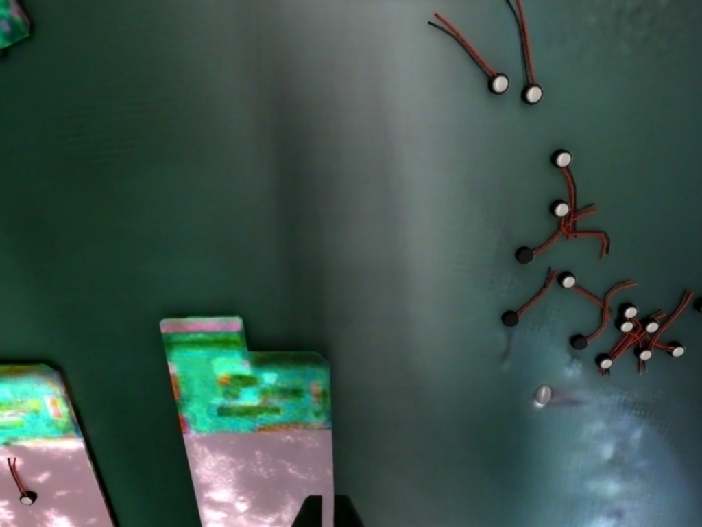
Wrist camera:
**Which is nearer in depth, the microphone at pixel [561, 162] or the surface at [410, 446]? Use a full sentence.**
Between the surface at [410, 446] and the microphone at pixel [561, 162], the nearer to the camera turns out to be the microphone at pixel [561, 162].

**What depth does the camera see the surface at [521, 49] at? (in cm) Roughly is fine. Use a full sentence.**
The estimated depth of the surface at [521, 49] from the camera is 9 cm.

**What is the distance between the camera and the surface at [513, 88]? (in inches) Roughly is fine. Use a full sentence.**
In camera coordinates, the surface at [513, 88] has a depth of 4 in.

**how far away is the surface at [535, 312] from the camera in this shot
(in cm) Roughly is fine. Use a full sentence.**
Relative to the camera, the surface at [535, 312] sits at a depth of 12 cm.

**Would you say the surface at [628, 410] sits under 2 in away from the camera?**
Nope

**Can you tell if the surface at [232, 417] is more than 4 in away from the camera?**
Yep

